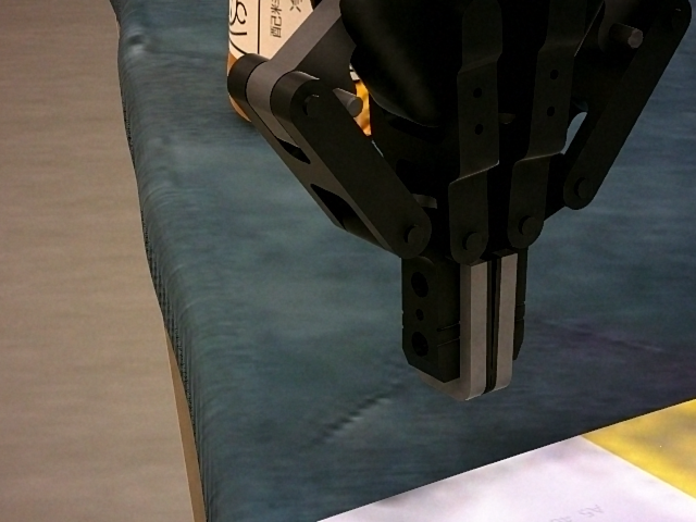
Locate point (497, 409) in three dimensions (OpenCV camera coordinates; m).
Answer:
(0.039, 0.039, 0.645)

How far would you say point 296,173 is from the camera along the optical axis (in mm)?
572

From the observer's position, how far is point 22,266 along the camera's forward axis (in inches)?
98.67

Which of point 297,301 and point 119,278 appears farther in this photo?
point 119,278

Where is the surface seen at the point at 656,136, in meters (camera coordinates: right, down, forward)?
(0.105, -0.042, 0.832)

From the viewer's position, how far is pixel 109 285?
247.1cm

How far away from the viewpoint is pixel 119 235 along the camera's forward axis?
2.587m

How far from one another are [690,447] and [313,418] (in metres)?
0.098

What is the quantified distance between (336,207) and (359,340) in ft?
0.352

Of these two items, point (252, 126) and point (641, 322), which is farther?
point (252, 126)

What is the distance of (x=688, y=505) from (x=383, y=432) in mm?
87

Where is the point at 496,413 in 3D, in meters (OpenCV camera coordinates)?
(0.039, 0.040, 0.643)

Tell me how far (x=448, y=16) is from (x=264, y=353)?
0.494ft

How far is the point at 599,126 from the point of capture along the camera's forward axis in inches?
23.53

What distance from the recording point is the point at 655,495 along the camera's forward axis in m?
0.591

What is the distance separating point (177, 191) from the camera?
0.775 metres

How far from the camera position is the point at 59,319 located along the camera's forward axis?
7.862ft

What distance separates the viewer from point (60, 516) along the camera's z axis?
6.724 ft

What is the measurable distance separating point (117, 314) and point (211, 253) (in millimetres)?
1689

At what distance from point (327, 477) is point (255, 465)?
0.062 feet

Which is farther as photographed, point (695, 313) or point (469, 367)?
point (695, 313)

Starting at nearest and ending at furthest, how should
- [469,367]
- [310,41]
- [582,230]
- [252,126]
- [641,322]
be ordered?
[310,41], [469,367], [641,322], [582,230], [252,126]

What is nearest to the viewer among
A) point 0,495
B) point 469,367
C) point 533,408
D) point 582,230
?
point 469,367
